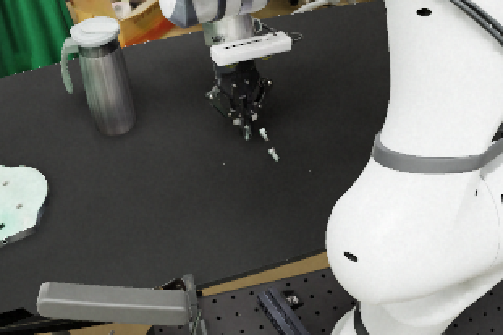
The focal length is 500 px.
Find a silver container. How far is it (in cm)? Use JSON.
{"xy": [102, 91], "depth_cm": 91.8}
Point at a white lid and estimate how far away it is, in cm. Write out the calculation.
Pixel: (97, 36)
Opposite edges: (72, 39), (117, 24)
Size in the image = sqrt((117 - 72)**2 + (39 - 24)**2) = 47 px
Physical size ~ 8.5 cm
Distance from the camera = focal length * physical size / size in the image = 500 * 8.5 / 47 = 90.4 cm
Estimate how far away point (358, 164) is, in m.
0.919
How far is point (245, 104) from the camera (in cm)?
91.2
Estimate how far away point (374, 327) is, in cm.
51.1
